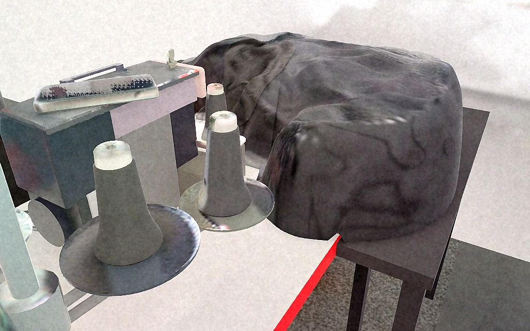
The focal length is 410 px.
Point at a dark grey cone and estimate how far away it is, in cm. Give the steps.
Position in the image: (117, 193)
Edges: (127, 143), (128, 265)
Span in pixels = √((128 − 127)² + (265 − 143)²) = 122 px
True span ≈ 11.2 cm
Distance from the camera = focal length × true span / span in pixels = 410 × 11.2 / 122 = 37.6 cm
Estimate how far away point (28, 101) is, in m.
0.586
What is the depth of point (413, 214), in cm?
70.7
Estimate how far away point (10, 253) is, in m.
0.304
